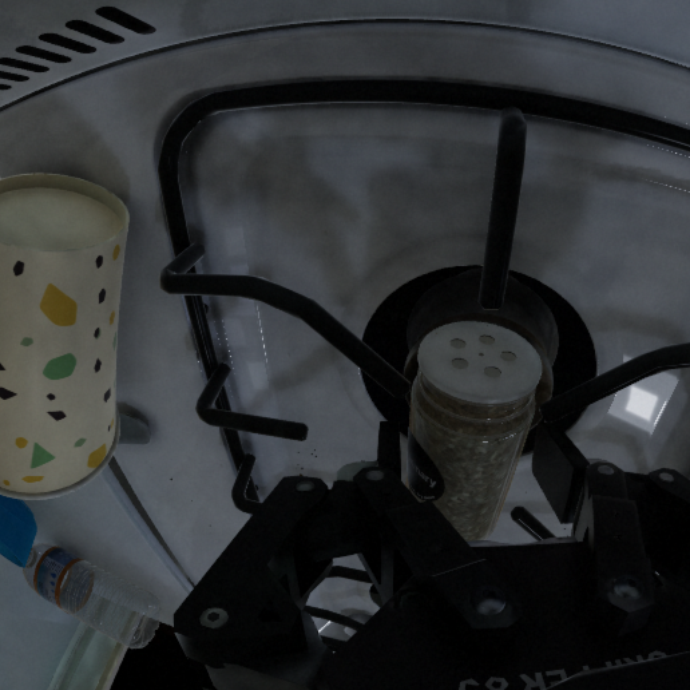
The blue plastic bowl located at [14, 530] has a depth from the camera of 13.3 inches.
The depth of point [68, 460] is 6.5 inches.
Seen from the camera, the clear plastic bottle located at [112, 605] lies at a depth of 14.2 inches.
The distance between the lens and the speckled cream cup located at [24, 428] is 5.6 inches.
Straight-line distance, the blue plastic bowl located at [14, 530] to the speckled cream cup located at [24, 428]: 12.3 inches.
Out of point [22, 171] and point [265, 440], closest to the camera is point [22, 171].
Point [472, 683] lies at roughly 2.2 inches from the camera.
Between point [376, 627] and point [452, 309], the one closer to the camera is point [376, 627].
